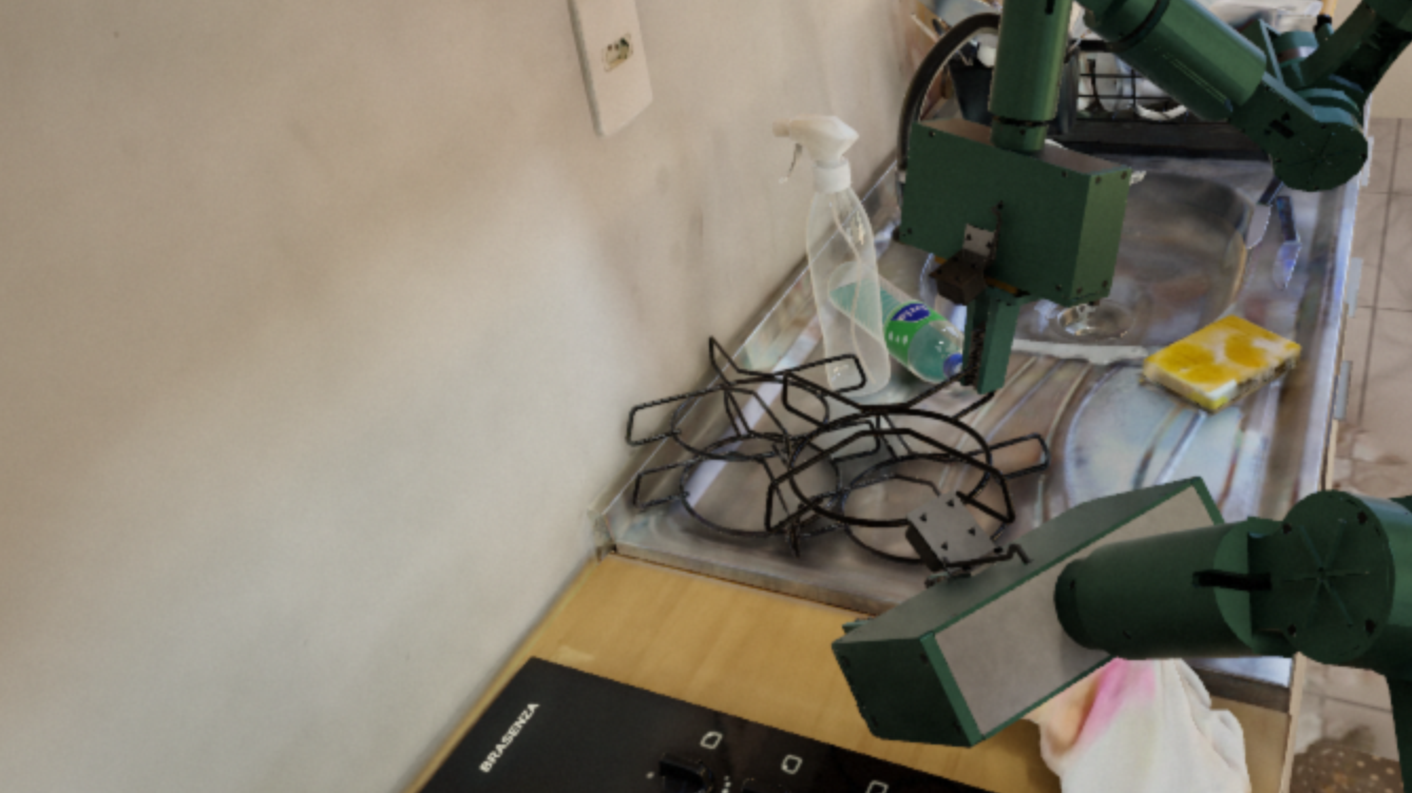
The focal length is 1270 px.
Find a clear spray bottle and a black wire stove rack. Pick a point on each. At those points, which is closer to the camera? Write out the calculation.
Clear spray bottle: at (832, 266), depth ≈ 110.7 cm
Black wire stove rack: at (815, 507), depth ≈ 82.2 cm
Depths: 82.2 < 110.7
Answer: black wire stove rack
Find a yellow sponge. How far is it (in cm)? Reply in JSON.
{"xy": [1223, 363], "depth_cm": 108.9}
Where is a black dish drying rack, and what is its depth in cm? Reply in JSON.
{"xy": [1066, 108], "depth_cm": 149.9}
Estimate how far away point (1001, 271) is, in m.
0.84
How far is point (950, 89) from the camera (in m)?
1.66
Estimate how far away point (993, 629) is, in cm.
48.4
